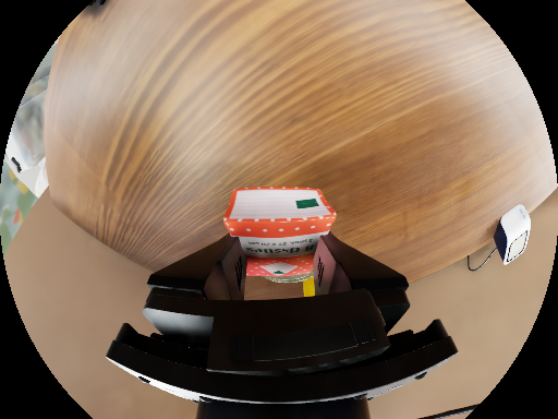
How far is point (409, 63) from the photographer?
8.8 cm

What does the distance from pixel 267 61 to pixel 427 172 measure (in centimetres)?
18.7

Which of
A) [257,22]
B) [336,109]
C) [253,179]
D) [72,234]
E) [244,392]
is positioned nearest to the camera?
[244,392]

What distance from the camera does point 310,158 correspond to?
15.8 centimetres

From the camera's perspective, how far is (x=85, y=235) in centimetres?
25.9

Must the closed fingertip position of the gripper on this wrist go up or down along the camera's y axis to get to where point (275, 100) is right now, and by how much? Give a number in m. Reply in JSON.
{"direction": "up", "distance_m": 0.093}

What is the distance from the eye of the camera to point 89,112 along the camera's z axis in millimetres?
104

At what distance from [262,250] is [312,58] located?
0.12m

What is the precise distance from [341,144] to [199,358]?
160 millimetres

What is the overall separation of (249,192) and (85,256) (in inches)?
16.40

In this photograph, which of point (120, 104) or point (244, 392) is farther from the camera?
point (120, 104)

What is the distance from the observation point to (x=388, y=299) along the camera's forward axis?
46 millimetres

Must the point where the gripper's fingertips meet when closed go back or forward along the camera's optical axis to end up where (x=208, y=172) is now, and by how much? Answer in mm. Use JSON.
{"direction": "forward", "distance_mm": 39}

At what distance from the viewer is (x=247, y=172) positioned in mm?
170

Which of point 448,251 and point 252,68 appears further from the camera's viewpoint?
point 448,251

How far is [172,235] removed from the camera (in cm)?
24.8

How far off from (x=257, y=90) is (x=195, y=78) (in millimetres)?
46

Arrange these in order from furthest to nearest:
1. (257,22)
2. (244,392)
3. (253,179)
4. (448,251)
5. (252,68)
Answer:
(448,251), (253,179), (252,68), (257,22), (244,392)

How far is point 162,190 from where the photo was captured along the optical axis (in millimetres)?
184

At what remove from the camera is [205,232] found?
0.792 ft

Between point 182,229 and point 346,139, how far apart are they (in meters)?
0.22

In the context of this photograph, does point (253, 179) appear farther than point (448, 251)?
No

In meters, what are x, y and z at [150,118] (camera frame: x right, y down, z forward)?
(-0.106, -0.075, 0.123)

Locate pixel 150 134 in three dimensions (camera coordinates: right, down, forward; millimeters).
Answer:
(-112, -65, 134)

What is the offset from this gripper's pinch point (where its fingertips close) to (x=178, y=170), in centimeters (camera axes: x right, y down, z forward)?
(-9.7, -5.4, 3.6)

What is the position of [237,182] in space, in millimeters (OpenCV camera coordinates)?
(-40, -25, 178)

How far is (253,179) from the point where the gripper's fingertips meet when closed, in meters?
0.07
